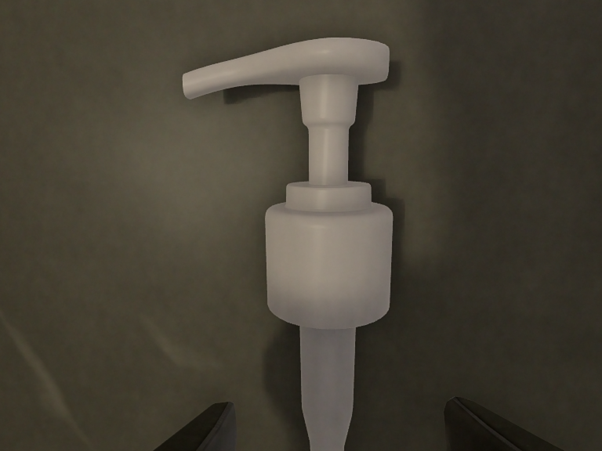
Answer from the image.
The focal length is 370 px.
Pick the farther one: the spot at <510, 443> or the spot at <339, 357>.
spot at <339, 357>
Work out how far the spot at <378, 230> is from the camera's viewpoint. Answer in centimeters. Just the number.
7.4
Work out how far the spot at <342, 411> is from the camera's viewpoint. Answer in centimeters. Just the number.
8.7
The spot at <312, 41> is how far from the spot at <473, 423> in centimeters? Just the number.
7.8
